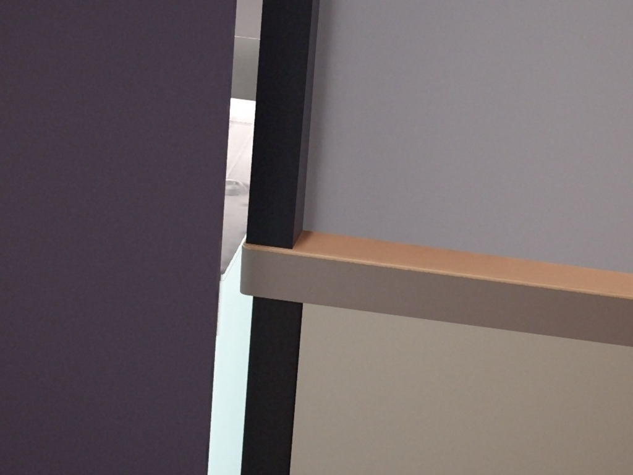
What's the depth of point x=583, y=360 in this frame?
Close to 539 millimeters.
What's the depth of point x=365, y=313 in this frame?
Close to 544 millimeters.
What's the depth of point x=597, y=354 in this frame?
Close to 538 millimeters.
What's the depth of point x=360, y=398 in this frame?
Close to 552 millimeters.
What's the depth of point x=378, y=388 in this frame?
Close to 550 millimeters.
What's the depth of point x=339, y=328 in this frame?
Close to 546 millimeters.
